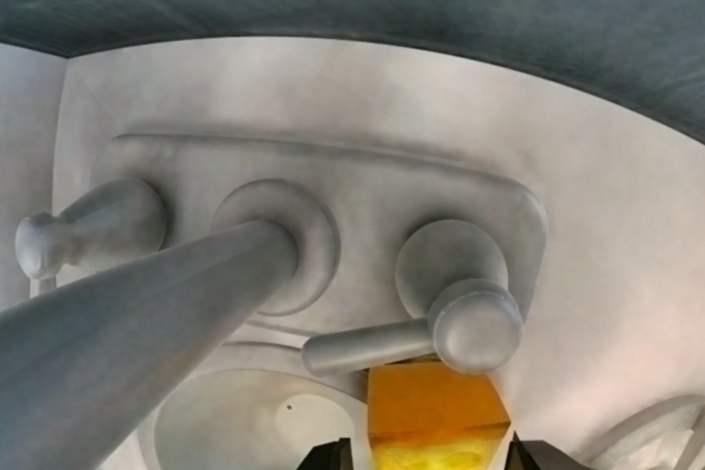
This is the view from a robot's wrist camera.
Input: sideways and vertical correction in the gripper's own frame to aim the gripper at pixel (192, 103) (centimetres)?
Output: 8.0 to the left, then 11.9 up
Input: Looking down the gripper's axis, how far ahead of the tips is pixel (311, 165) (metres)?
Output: 0.007
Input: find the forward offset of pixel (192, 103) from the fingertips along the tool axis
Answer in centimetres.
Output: 2.1
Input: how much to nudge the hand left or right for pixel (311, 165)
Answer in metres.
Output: 0.034 to the left
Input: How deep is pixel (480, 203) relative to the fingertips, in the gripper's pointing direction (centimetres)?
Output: 0.6
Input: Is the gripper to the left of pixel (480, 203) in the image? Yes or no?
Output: yes
